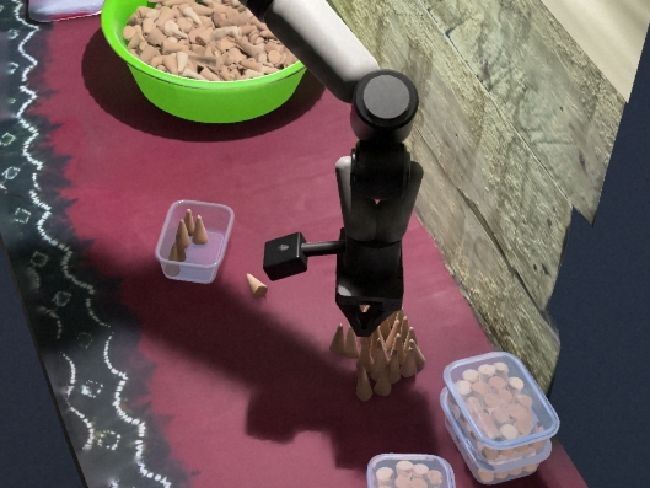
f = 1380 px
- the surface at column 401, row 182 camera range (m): 1.34
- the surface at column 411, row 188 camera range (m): 1.35
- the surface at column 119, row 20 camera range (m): 1.83
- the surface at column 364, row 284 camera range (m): 1.38
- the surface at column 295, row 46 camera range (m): 1.36
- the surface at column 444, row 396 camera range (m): 1.44
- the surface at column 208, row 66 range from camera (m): 1.76
